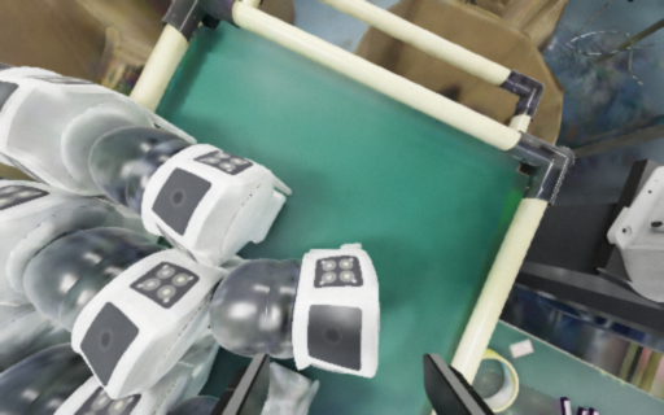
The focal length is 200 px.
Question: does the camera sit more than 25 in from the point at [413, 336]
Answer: no

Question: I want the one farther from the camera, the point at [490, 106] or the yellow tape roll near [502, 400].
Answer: The point at [490, 106], I'd say.

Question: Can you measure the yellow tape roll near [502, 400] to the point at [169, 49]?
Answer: I get 71.1 cm.

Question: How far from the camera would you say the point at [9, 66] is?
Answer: Roughly 18.1 cm.

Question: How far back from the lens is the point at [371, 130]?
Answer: The camera is 31.1 cm from the point at [371, 130].

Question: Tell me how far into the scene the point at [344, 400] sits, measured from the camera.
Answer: About 29.2 cm from the camera.

